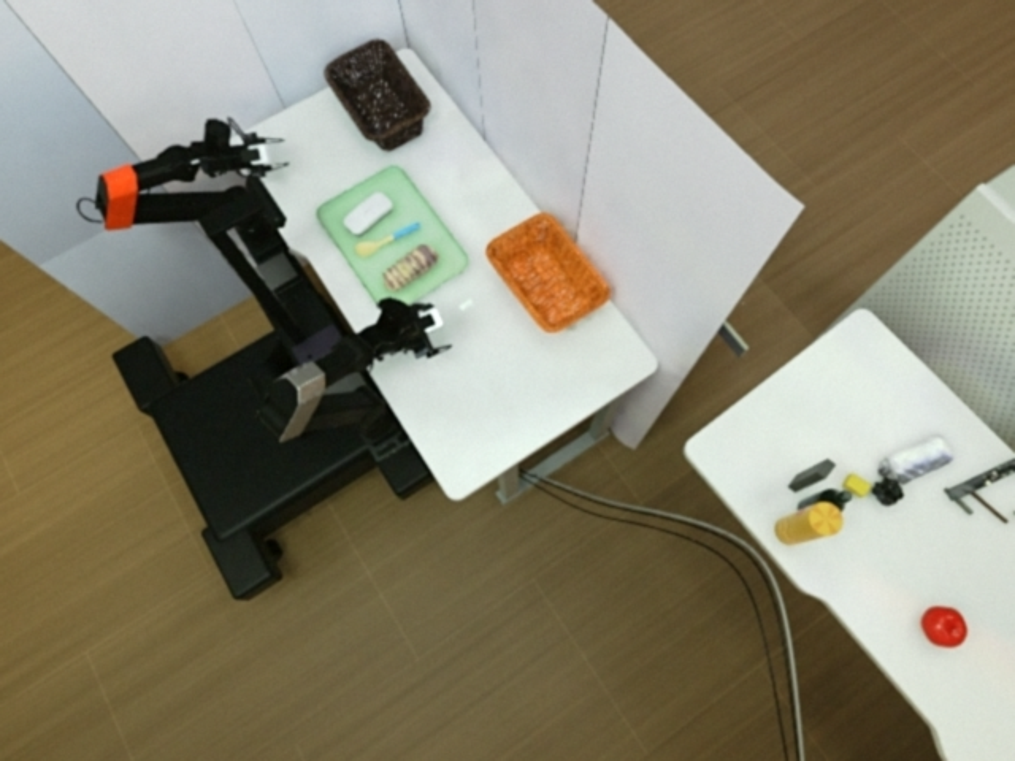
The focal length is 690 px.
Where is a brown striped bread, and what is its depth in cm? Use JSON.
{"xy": [397, 276], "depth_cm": 171.2}
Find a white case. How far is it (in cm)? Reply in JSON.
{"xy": [378, 210], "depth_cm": 178.6}
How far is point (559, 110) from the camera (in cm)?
141.0
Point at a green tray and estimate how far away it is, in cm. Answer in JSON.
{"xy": [370, 273], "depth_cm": 175.9}
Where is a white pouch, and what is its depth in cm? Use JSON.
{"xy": [923, 463], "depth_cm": 155.3}
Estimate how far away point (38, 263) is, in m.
1.901
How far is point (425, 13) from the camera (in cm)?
174.2
